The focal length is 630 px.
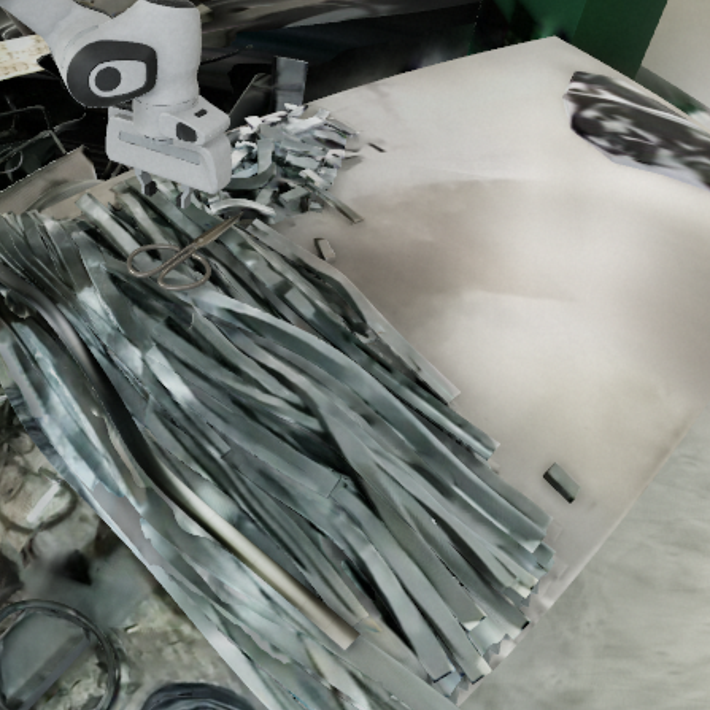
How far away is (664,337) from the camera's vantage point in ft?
3.402

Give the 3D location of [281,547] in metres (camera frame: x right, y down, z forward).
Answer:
(-0.084, 0.213, 0.681)

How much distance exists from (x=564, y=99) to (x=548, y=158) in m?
0.335

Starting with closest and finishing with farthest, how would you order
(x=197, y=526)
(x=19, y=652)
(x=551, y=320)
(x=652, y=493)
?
(x=197, y=526) → (x=551, y=320) → (x=19, y=652) → (x=652, y=493)

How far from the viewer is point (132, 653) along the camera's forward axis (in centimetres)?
121.8

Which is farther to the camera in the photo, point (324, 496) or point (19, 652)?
point (19, 652)

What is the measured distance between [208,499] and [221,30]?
145.5 cm

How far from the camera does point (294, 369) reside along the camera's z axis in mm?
834

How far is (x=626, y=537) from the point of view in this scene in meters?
1.506

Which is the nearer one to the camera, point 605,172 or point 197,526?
point 197,526

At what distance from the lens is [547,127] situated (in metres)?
1.437

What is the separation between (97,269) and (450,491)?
0.599 meters

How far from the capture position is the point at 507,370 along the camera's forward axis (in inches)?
37.18

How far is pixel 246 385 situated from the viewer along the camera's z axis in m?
0.792

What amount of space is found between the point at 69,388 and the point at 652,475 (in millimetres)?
847

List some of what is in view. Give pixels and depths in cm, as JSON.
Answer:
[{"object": "long grey strip", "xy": [318, 320], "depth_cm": 87.2}]

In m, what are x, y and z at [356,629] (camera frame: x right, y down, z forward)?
(-0.003, 0.297, 0.641)

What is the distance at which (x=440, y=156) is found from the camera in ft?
4.211
